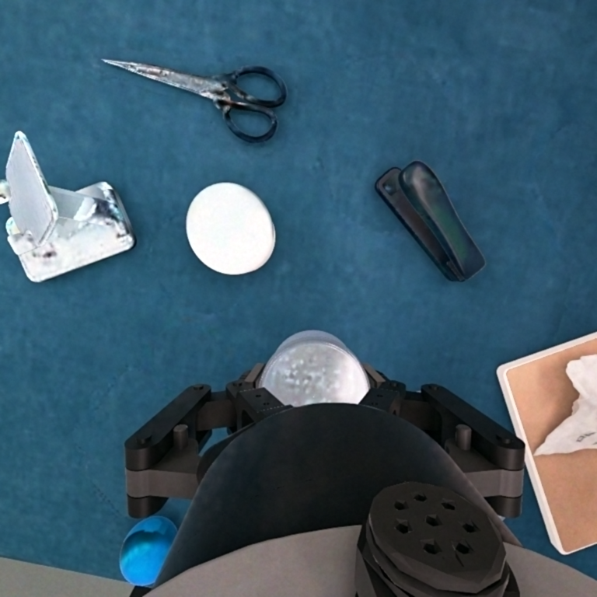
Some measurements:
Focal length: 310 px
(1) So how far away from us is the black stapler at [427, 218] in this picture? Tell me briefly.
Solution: From the lens, the black stapler at [427, 218] is about 10.2 in away.
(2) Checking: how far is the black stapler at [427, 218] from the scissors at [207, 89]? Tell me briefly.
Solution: The black stapler at [427, 218] and the scissors at [207, 89] are 9.0 in apart.
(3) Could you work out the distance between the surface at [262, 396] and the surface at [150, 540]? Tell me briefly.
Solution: As the crow flies, the surface at [262, 396] to the surface at [150, 540] is 10.5 in.
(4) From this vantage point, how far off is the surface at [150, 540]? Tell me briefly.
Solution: Relative to the camera, the surface at [150, 540] sits at a depth of 11.3 in.
